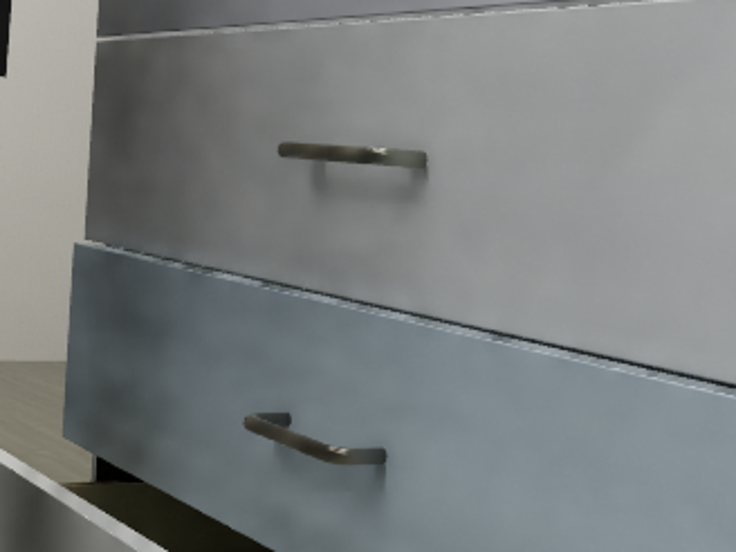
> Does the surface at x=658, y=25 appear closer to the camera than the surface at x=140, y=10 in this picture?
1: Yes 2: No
1
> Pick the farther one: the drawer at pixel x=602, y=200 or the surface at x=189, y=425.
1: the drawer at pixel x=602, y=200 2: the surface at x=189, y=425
2
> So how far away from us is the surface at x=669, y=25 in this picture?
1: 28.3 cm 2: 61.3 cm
2
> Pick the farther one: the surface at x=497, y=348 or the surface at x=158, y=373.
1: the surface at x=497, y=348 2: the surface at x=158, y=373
2
